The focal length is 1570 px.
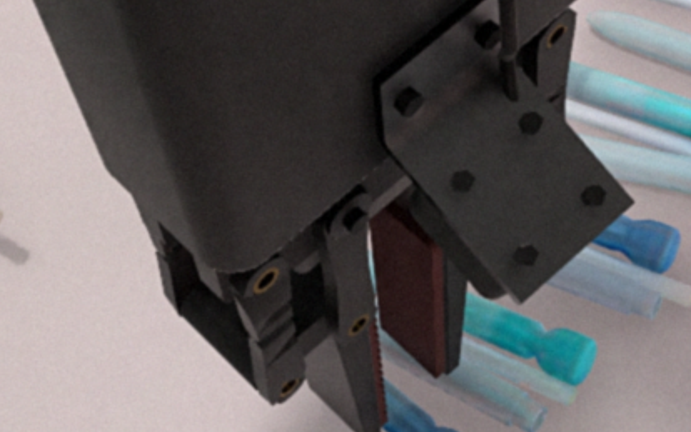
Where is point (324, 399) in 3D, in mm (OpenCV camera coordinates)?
(-5, 47, 399)

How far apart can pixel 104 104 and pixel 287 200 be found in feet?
0.11

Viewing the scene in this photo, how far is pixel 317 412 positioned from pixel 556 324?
0.232 feet

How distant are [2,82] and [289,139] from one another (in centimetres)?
29.7

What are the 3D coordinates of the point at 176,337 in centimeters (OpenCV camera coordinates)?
(-4.8, 3.4, 43.8)

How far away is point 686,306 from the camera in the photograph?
1.419 ft

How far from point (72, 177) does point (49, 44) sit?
0.216 feet

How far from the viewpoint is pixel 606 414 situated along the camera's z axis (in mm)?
412

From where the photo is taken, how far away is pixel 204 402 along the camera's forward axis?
1.385ft

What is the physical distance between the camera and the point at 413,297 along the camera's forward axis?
373mm

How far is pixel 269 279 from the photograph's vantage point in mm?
280

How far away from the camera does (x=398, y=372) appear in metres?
0.42

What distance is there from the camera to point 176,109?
21.8cm

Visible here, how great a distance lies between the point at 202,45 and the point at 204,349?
23.6 cm

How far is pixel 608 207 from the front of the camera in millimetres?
265

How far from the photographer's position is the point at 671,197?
18.21 inches

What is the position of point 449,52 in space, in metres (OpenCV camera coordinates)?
(0.017, -0.026, 0.254)

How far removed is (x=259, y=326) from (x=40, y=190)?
0.21 metres
